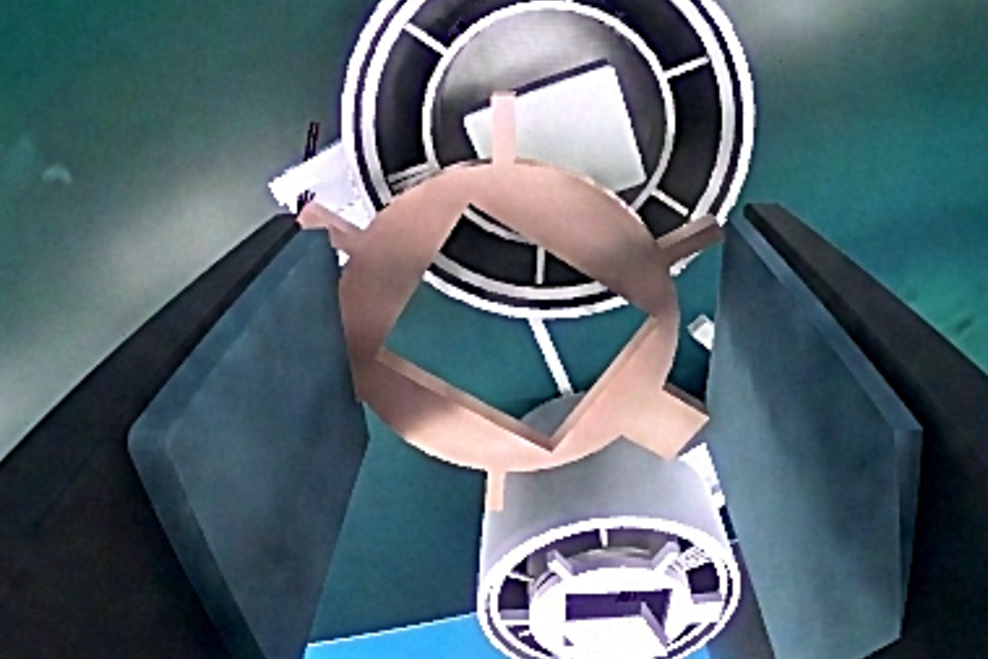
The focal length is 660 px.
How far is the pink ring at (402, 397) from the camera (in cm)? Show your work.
Real span ≈ 4.3 cm
Edges: (346, 352), (721, 230)
Span in pixels = √((721 − 346)² + (352 − 230)²) = 394 px
Distance from the camera = focal length × real span ÷ span in pixels = 660 × 4.3 ÷ 394 = 7.2 cm
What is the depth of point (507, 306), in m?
0.105
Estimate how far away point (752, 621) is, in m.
0.286
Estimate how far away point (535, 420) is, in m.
0.168
